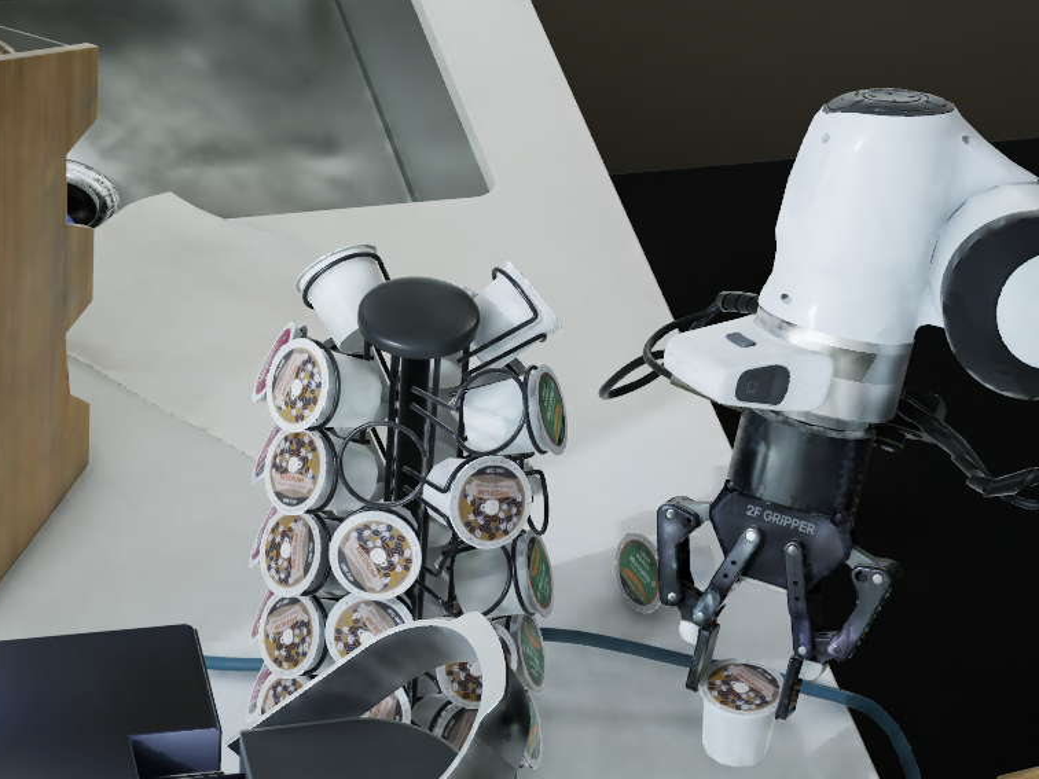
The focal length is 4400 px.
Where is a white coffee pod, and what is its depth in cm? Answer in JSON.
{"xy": [735, 717], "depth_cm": 247.3}
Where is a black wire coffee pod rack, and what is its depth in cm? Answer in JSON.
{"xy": [388, 323], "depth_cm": 236.2}
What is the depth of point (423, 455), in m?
2.348
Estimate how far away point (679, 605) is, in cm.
248.1
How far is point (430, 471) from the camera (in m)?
2.403
